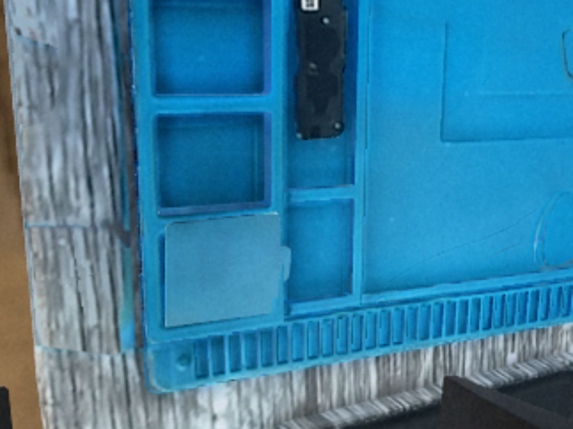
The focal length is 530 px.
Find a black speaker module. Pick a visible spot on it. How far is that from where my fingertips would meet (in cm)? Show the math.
Where the fingertips would meet: at (224, 411), depth ≈ 10.9 cm
Black speaker module: at (321, 107), depth ≈ 19.9 cm
Ahead = object depth - fingertip depth = 19.9 - 10.9 = 9.0 cm
Right of the fingertips ≈ 2.7 cm
Down from the fingertips ≈ -7.3 cm
Total distance = √(ahead² + right² + down²) = √(9.0² + 2.7² + (-7.3)²) = 11.9 cm
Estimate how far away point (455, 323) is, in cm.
23.9
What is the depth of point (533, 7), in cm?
22.8
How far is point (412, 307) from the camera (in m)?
0.230
